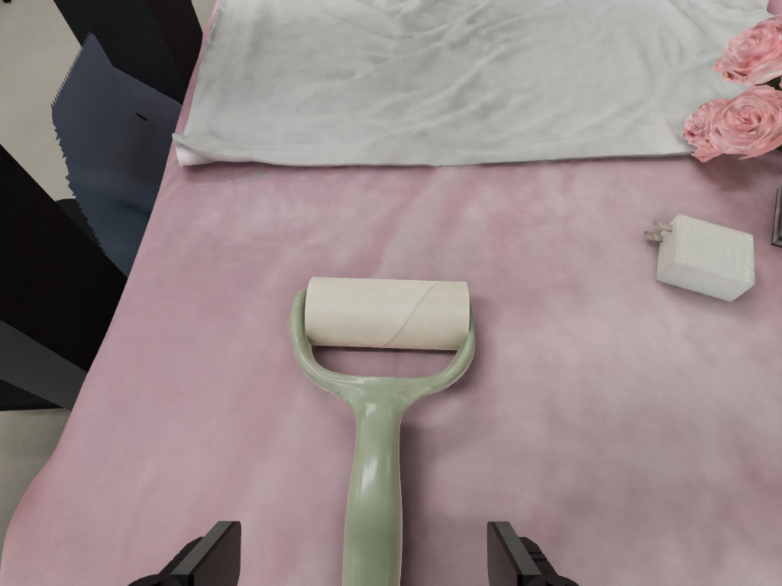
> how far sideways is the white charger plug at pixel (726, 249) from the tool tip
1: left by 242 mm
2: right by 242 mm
2
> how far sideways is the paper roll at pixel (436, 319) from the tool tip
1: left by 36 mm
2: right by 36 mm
2
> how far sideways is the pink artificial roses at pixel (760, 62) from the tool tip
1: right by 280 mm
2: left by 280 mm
1
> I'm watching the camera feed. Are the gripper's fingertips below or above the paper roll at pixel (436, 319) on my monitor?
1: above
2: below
2
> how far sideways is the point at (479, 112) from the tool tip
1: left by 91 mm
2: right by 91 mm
2
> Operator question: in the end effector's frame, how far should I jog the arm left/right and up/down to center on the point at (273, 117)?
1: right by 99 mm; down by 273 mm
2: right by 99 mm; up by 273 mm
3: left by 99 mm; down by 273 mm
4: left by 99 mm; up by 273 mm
4
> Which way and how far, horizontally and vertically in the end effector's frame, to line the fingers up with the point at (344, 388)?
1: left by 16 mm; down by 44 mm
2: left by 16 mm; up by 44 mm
2
